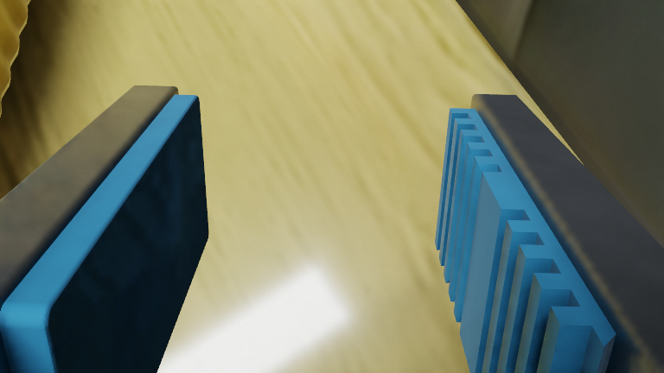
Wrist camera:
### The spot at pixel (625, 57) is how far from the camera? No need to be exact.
18 centimetres.

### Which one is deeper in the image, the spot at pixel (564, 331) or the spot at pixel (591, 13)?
The spot at pixel (591, 13).

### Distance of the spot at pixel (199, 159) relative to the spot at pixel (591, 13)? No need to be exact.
15 centimetres.

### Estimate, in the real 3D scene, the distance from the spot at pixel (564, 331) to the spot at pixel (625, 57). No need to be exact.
17 centimetres.

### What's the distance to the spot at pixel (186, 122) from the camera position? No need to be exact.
7 centimetres.

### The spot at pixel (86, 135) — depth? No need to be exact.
6 centimetres.

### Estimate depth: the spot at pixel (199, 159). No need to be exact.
8 centimetres.

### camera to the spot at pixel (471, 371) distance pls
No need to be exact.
6 centimetres.

